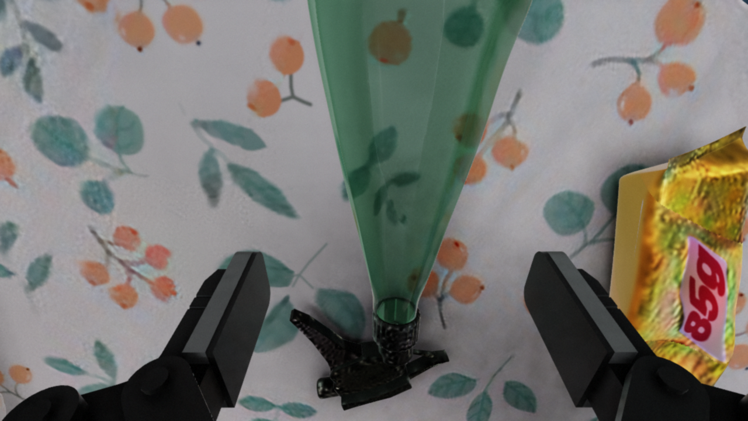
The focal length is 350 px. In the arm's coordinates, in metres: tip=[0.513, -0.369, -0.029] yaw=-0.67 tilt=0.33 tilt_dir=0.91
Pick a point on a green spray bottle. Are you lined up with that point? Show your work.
Green spray bottle: pixel (390, 137)
Going straight down, the gripper lands at: (390, 221)
Offset right in the image ≈ -0.001 m
Offset up in the image ≈ 0.040 m
Image right, in the arm's axes = (cos(yaw), sin(yaw)) = (cos(-0.67), sin(-0.67)) = (0.784, -0.621)
Image up, in the arm's axes = (-sin(yaw), cos(yaw)) = (0.621, 0.784)
Move = offset right · image right + offset up · image up = -0.001 · (0.784, -0.621) + 0.040 · (0.621, 0.784) = (0.024, 0.032) m
New position = tip + move = (0.513, -0.369) + (0.024, 0.032) = (0.537, -0.337) m
Length of the move = √(0.024² + 0.032²) = 0.040 m
Lined up (within 0.02 m)? 0.040 ≥ 0.02, so no
